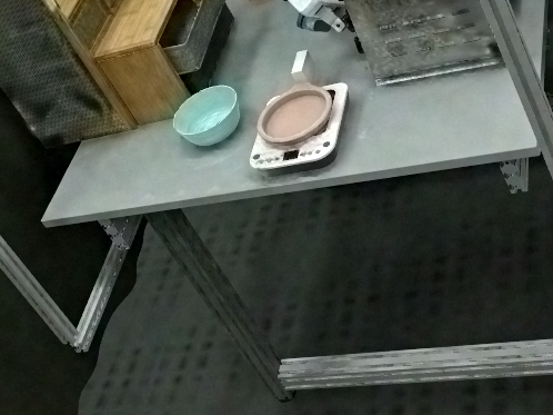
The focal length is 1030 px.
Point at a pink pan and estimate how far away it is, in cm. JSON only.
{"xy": [282, 125], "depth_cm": 171.4}
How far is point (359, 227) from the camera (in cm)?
276.0
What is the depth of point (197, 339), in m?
2.717
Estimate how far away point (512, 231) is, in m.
2.499
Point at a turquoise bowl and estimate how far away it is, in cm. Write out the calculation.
Pixel: (210, 125)
Endpoints: (177, 132), (237, 102)
Size in the image = √((237 - 177)² + (132 - 102)²) = 67 px
Real size ≈ 11.8 cm
Distance = focal length × real size / size in the image = 1030 × 11.8 / 67 = 181.4 cm
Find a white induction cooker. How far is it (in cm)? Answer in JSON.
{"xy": [263, 151], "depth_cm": 168.7}
